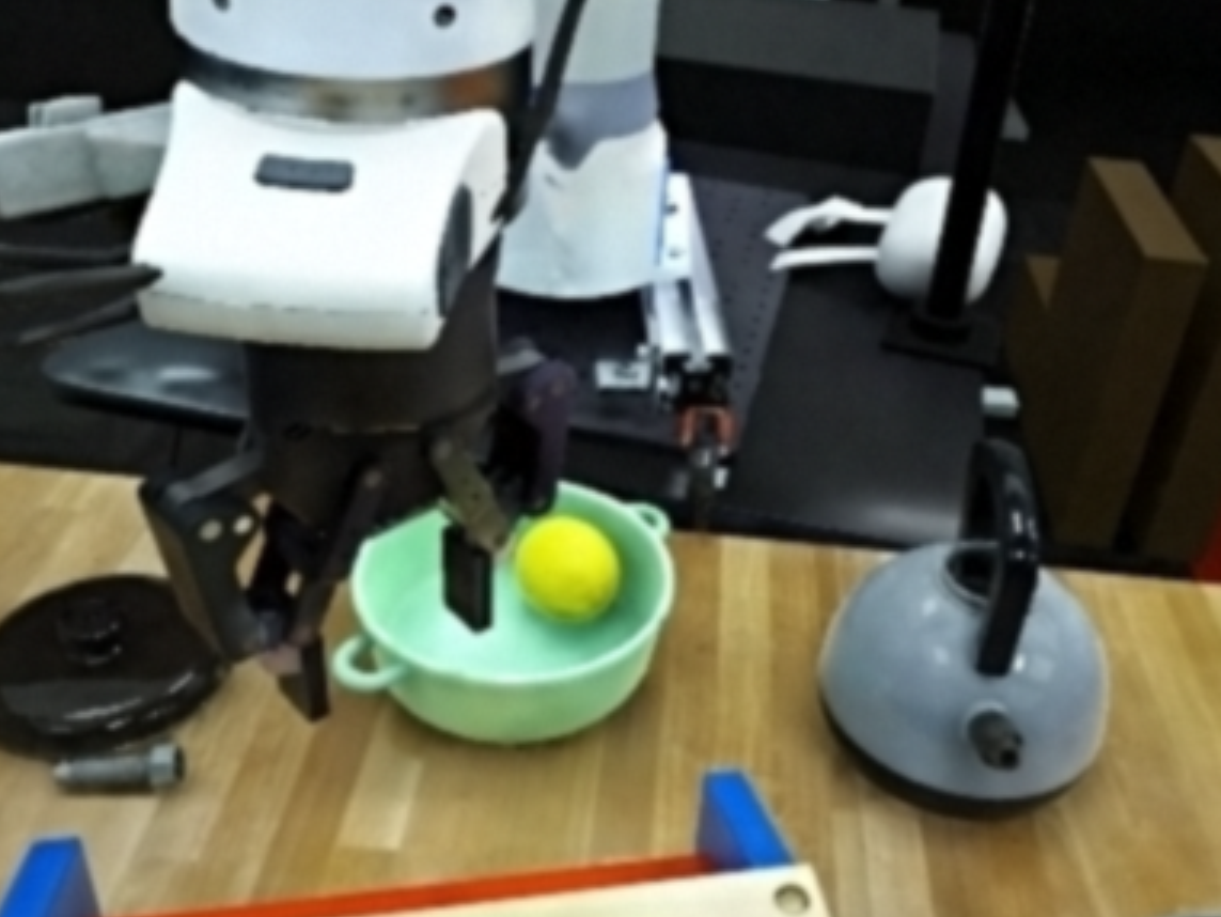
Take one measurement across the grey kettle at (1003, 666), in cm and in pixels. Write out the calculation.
Real span ≈ 12.7 cm
Endpoints: (882, 564), (1098, 747)
Apparent span = √((1098 - 882)² + (747 - 564)²) = 283 px
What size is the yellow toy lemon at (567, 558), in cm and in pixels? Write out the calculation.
Real span ≈ 5.2 cm
Endpoints: (567, 519), (567, 621)
Apparent span = 621 - 519 = 102 px
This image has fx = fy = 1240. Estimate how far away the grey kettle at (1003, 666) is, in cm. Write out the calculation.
Depth = focal length · real span / apparent span = 1240 · 12.7 / 283 = 55.6 cm
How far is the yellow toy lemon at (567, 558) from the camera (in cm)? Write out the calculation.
Depth = focal length · real span / apparent span = 1240 · 5.2 / 102 = 63.2 cm
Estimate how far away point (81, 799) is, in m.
0.539
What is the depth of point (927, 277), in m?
0.954
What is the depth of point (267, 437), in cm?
35.3
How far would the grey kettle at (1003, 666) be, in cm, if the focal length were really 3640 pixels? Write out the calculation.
Depth = focal length · real span / apparent span = 3640 · 12.7 / 283 = 163.3 cm
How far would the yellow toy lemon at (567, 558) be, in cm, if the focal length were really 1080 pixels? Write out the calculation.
Depth = focal length · real span / apparent span = 1080 · 5.2 / 102 = 55.1 cm
